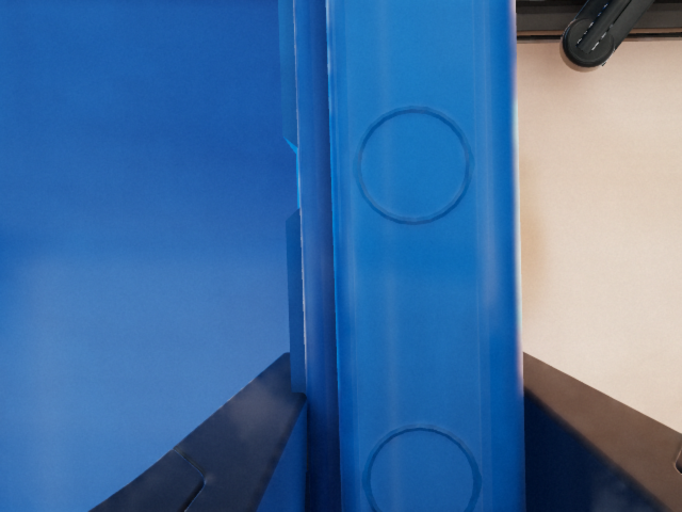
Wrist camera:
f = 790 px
(1) How much more depth does the surface at column 522, row 162 have than the surface at column 295, row 369 in mm?
Solution: ~257 mm
(2) How much more depth does the surface at column 140, row 436 have than the surface at column 402, row 14 in mm?
Solution: ~216 mm
(3) How much more depth does the surface at column 104, row 362 have than the surface at column 385, row 290 in mm?
Solution: ~214 mm
(4) How far away from the viewer does the surface at column 234, row 130 sit in mm?
Solution: ~280 mm
(5) If I drew a straight line from the surface at column 140, row 436 to the surface at column 402, row 14, how long would it be in mm?
Solution: ~247 mm
